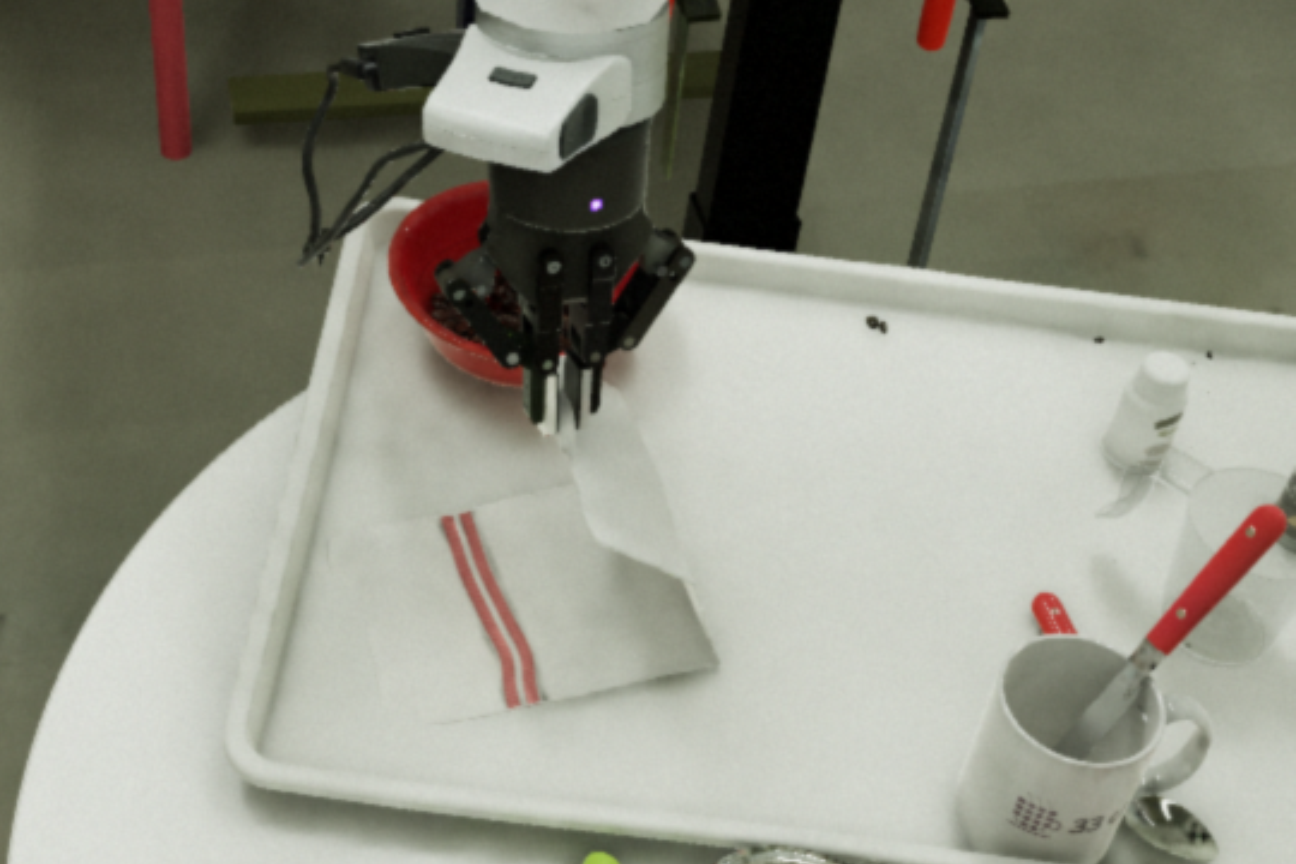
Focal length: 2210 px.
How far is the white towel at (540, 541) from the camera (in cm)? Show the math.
Real span: about 17.4 cm
Edges: (364, 599), (666, 501)
Apparent span = sqrt((666 - 364)^2 + (599 - 501)^2) = 318 px
Distance from the camera = focal length * real span / apparent span = 2210 * 17.4 / 318 = 120.9 cm
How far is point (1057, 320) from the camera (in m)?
1.373
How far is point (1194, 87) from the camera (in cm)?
285.6
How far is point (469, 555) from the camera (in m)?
1.207
